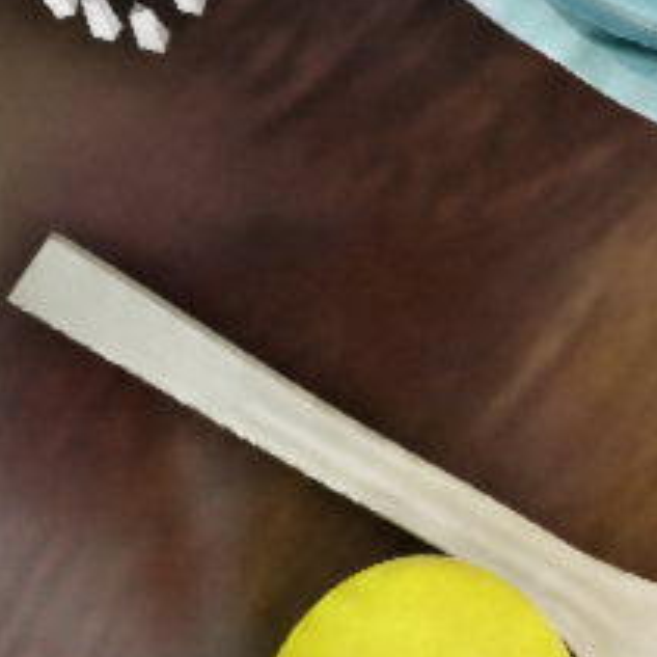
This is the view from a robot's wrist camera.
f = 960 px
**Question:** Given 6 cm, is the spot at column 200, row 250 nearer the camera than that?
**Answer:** no

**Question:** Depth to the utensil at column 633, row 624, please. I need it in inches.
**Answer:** about 5.8 in

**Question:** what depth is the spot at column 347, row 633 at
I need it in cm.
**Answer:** about 12.0 cm

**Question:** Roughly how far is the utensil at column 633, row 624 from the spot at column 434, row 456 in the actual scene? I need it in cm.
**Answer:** about 4.1 cm

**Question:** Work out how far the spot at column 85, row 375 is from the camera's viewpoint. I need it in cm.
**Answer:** about 13.2 cm

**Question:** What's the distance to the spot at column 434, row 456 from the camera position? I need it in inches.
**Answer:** about 5.7 in

